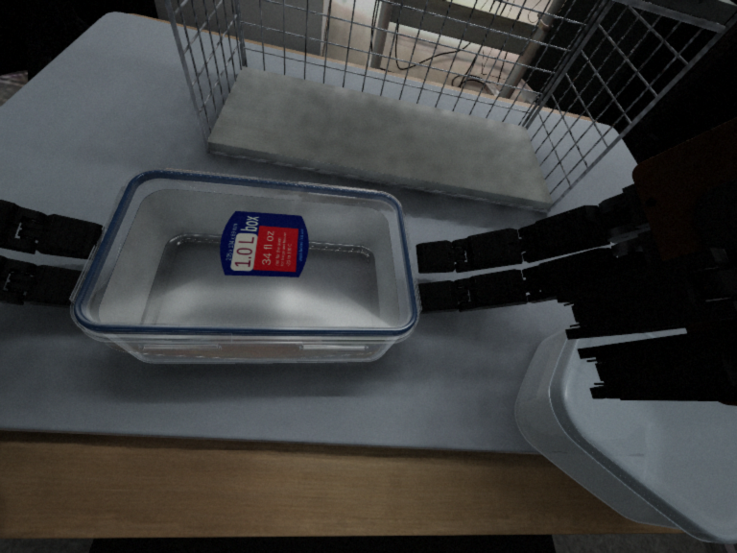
Question: what is distance of the white wire basket near (278, 103) to the camera
Use a full sentence.
Answer: From the lens, the white wire basket near (278, 103) is about 372 millimeters away.

Question: Give the depth of the blue rimmed container near (360, 276) relative to the camera. Use a full sentence.
Answer: The range from the camera to the blue rimmed container near (360, 276) is 206 millimeters.

Question: Could you estimate how far the surface at (232, 409) is from the camera? Use a full sentence.
Answer: From the lens, the surface at (232, 409) is about 213 millimeters away.

